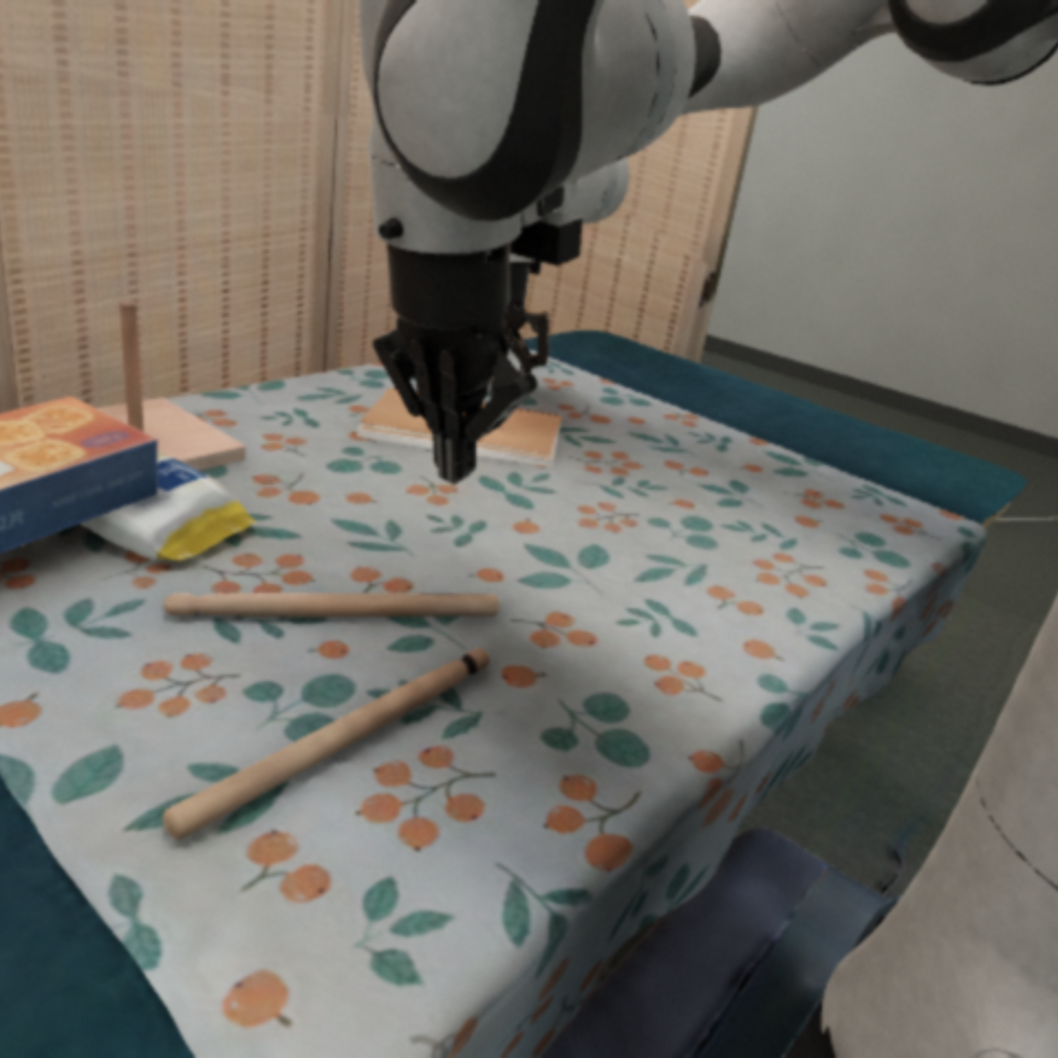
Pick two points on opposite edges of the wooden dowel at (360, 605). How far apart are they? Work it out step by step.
True size ≈ 23.5 cm
Edge pixels: (163, 605), (500, 605)
Size in the image = 500 - 163 = 337 px
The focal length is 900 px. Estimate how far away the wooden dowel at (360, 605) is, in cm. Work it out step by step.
Distance from the camera = focal length × true size / size in the image = 900 × 23.5 / 337 = 62.8 cm
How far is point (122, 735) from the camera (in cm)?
51.4
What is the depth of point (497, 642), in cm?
65.0
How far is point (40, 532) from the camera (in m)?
0.625
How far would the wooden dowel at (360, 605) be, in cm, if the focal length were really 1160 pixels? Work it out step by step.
Distance from the camera = focal length × true size / size in the image = 1160 × 23.5 / 337 = 80.9 cm
